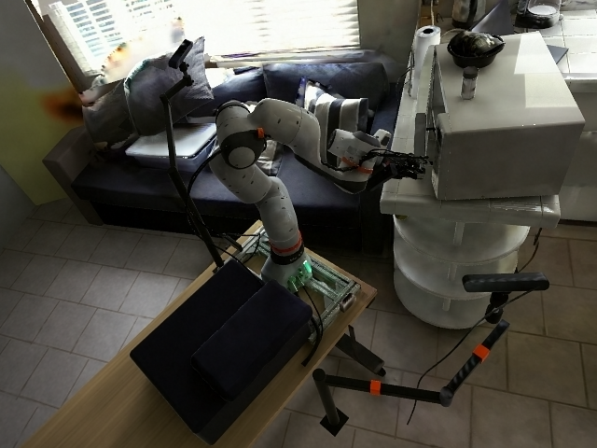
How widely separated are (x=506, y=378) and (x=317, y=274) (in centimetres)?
106.1

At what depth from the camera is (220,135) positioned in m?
1.13

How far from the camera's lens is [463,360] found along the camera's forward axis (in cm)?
211.0

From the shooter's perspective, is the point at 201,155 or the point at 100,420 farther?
the point at 201,155

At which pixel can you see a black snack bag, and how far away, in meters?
[485, 47], 1.452 meters

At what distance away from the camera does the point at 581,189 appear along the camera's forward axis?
2.27 meters

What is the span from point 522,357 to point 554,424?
0.29 meters

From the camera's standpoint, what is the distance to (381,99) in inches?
99.74

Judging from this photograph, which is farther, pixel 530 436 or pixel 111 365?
pixel 530 436

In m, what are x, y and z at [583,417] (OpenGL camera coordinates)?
(1.186, -0.808, -1.884)

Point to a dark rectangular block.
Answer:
(262, 331)

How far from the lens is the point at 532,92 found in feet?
4.51

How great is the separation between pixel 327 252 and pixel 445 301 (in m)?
0.76

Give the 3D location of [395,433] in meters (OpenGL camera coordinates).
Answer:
(0.424, -0.925, -1.949)

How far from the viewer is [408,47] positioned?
2.56 m

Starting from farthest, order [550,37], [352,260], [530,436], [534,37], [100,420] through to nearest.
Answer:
[352,260]
[550,37]
[530,436]
[534,37]
[100,420]

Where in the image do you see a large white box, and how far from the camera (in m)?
(521, 114), 1.320 m

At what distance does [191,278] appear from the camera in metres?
2.69

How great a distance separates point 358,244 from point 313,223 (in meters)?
0.33

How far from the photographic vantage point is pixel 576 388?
195.9cm
